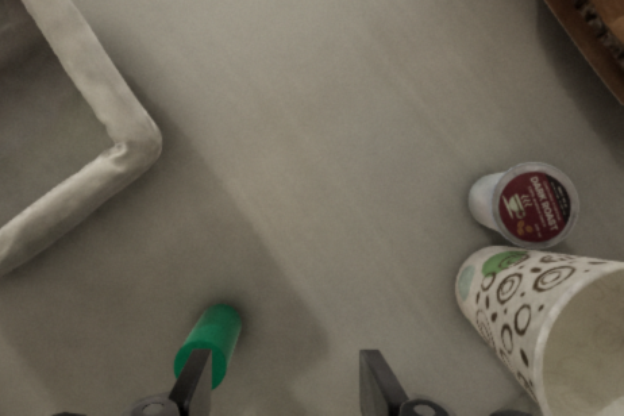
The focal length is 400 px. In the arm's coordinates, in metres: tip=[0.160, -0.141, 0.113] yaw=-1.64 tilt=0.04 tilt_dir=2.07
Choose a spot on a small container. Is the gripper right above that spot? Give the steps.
Small container: at (517, 210)
Going straight down, the gripper lands at: (288, 278)
Error right in the picture: about 0.132 m
Error up in the picture: about 0.052 m
Picture right, in the arm's axes = (cos(yaw), sin(yaw)) = (cos(-1.64), sin(-1.64)) = (-0.069, -0.998)
Picture up, in the arm's axes = (-sin(yaw), cos(yaw)) = (0.998, -0.069)
Move = error right * picture right + error up * picture up = 0.132 * (-0.069, -0.998) + 0.052 * (0.998, -0.069) = (0.043, -0.135) m
New position = tip + move = (0.160, -0.141) + (0.043, -0.135) = (0.203, -0.276) m
Distance to move = sqrt(0.043^2 + (-0.135)^2) = 0.142 m
Lined up (within 0.02 m)? 0.142 >= 0.02, so no
